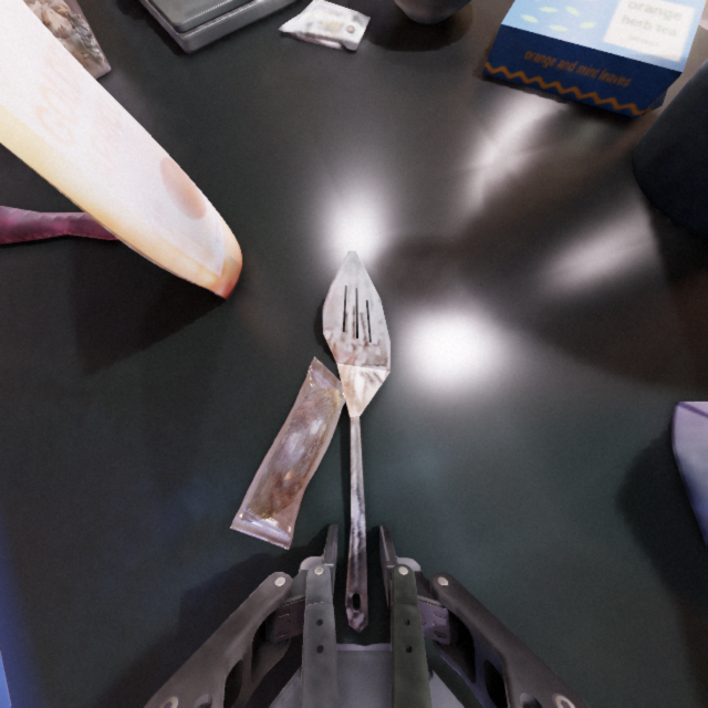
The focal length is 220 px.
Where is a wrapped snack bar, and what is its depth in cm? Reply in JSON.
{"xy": [284, 487], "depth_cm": 15.3}
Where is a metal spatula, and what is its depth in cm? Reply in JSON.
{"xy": [355, 365], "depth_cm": 18.9}
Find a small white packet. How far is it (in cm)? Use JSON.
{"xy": [342, 30], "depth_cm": 28.7}
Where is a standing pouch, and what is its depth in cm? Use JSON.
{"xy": [127, 198], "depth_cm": 11.2}
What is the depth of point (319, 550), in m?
0.160
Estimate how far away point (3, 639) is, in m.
0.148
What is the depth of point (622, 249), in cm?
21.9
